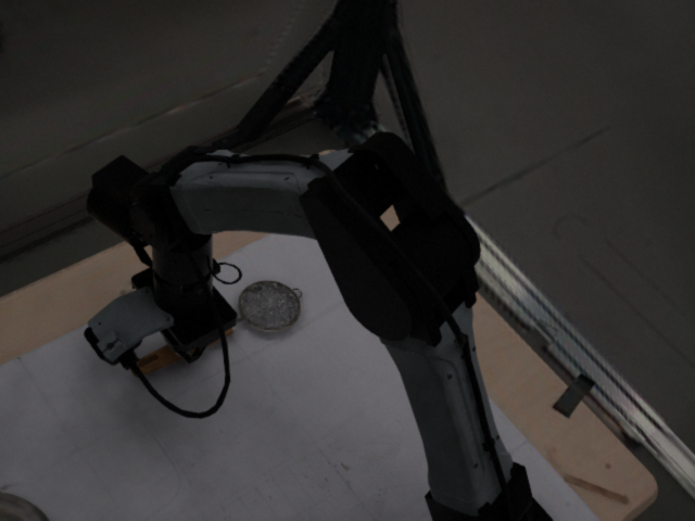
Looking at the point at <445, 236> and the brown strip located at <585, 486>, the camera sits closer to the point at <445, 236>.
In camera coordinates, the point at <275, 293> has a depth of 111 centimeters.
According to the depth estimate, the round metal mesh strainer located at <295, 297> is 112 centimeters from the camera.
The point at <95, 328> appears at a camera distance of 96 centimeters.
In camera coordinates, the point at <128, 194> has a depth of 90 centimeters.
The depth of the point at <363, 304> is 71 centimeters.
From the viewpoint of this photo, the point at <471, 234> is 72 centimeters away.
